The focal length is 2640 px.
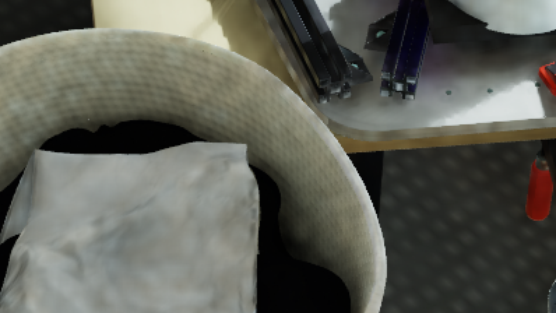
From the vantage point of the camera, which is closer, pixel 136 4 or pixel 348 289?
pixel 348 289

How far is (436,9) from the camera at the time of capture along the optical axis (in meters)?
2.350

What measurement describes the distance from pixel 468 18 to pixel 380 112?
0.116m

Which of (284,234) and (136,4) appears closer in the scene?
(284,234)

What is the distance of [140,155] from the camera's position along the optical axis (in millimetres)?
2036

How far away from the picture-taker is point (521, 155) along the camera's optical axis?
3.357m

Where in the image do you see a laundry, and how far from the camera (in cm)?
[158, 245], 201.6 cm

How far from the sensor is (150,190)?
2.012 m

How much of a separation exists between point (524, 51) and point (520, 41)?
0.042ft

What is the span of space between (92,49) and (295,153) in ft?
0.585

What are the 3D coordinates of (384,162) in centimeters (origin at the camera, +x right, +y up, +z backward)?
(13.5, -0.8, -334.4)

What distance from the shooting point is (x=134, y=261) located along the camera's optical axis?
2018mm

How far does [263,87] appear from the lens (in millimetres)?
2037

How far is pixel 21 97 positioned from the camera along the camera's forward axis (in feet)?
6.818

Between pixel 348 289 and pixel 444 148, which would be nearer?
pixel 348 289

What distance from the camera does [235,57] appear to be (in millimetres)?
2042

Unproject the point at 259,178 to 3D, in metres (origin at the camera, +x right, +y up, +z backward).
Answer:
(-0.015, -0.017, -2.066)
